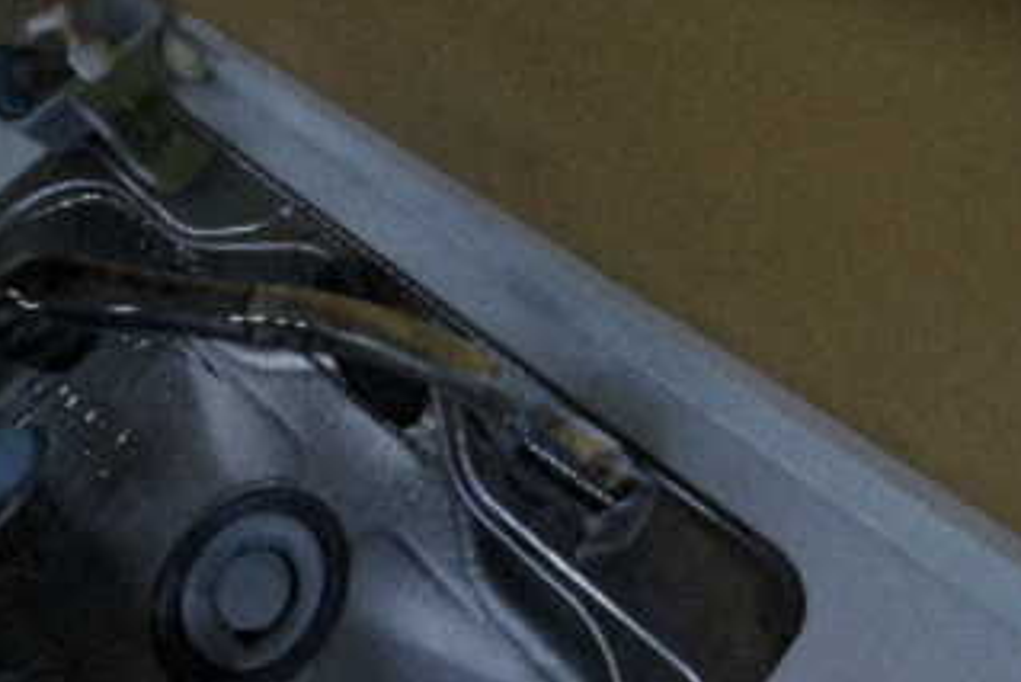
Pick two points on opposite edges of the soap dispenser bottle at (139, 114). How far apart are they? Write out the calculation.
Real size ≈ 19.9 cm
Edge pixels: (45, 10), (194, 176)
Size in the image = sqrt((194 - 45)^2 + (176 - 10)^2) = 223 px
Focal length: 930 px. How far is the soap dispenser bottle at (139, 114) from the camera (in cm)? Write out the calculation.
Depth = focal length * real size / size in the image = 930 * 19.9 / 223 = 83.0 cm
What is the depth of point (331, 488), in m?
0.90
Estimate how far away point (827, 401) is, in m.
0.54
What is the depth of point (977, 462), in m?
0.46
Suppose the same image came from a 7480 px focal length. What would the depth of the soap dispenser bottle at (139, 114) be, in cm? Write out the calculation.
Depth = focal length * real size / size in the image = 7480 * 19.9 / 223 = 667.5 cm
